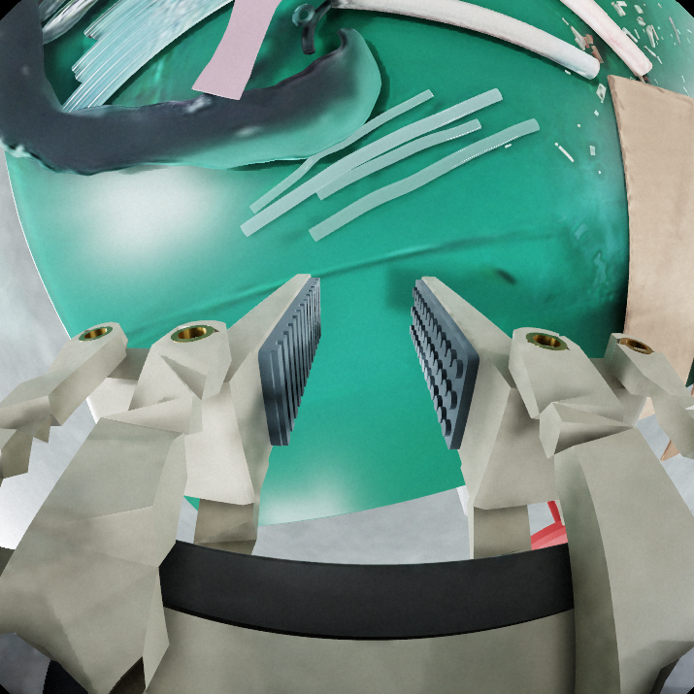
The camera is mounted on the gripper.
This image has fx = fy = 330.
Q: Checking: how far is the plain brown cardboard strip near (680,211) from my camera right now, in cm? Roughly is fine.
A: About 11 centimetres
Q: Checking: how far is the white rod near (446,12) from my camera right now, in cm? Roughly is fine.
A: About 8 centimetres
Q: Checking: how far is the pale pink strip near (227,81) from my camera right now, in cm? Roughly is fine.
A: About 8 centimetres
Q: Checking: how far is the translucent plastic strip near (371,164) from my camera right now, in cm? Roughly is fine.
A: About 12 centimetres
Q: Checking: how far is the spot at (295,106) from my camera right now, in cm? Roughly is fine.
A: About 10 centimetres
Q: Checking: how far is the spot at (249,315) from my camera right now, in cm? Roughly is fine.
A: About 6 centimetres
